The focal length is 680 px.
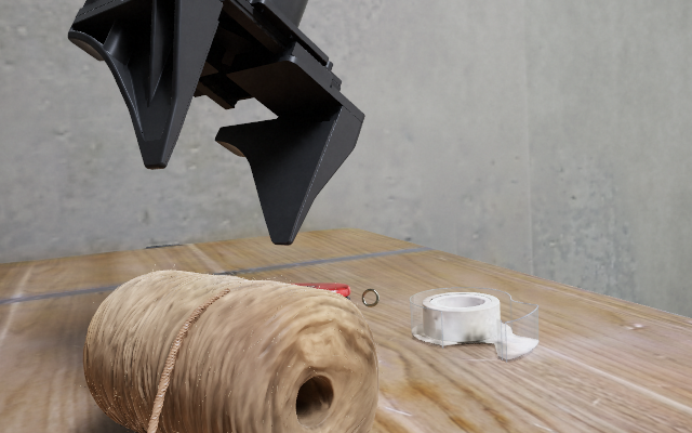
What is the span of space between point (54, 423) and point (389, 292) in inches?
10.64

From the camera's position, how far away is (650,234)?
3.611ft

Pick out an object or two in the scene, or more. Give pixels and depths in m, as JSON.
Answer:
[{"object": "tape roll", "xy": [490, 306], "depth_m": 0.378}]

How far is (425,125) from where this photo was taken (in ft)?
3.083

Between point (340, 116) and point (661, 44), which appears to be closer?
point (340, 116)

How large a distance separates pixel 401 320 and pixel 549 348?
0.101 m

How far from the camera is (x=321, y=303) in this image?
0.221 m

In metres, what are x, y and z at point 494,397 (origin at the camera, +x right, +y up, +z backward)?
(0.066, -0.080, -0.300)

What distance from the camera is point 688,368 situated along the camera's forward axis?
0.322 m

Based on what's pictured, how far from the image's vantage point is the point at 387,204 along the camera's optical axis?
3.039 feet

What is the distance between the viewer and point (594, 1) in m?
1.030

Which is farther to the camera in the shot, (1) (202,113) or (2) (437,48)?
(2) (437,48)

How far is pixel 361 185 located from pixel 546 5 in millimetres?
394

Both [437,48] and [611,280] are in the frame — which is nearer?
[437,48]

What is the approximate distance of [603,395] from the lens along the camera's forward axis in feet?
0.970

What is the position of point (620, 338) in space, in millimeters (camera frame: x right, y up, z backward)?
(151, -67, -374)

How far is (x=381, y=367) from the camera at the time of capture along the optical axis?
34.7cm

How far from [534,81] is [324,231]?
0.394 meters
